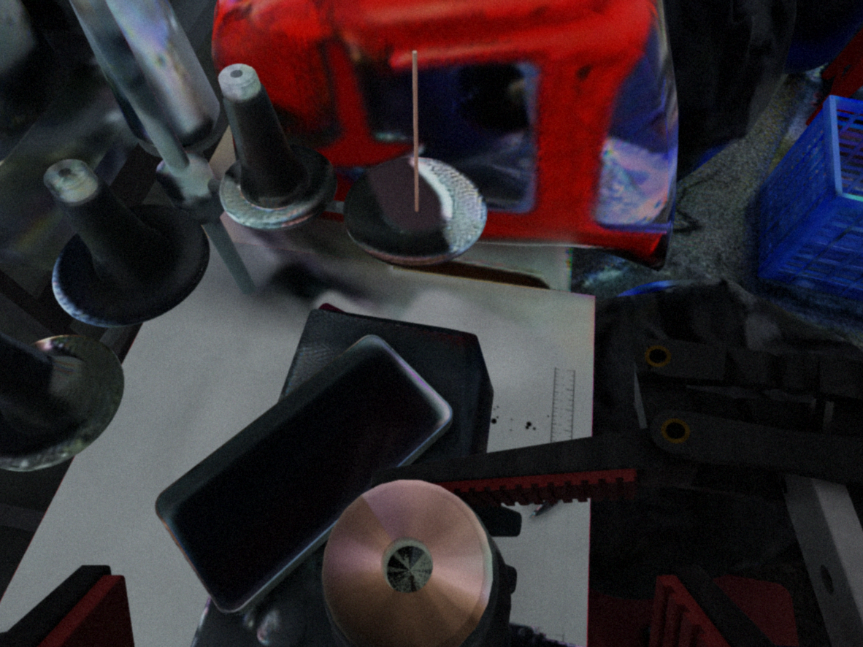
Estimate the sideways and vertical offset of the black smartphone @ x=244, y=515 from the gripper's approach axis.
left: 89 mm and down: 83 mm
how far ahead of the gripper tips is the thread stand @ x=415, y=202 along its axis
371 mm
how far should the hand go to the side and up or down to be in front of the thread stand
right: 3 mm and up: 95 mm
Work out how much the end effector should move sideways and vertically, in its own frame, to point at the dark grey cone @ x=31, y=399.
left: 276 mm and down: 50 mm
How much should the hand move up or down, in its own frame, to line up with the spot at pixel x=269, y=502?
down: 77 mm
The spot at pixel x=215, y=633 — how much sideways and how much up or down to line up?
left: 99 mm and down: 134 mm
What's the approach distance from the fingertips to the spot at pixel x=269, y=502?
165 mm
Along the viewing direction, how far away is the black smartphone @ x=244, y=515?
274 mm
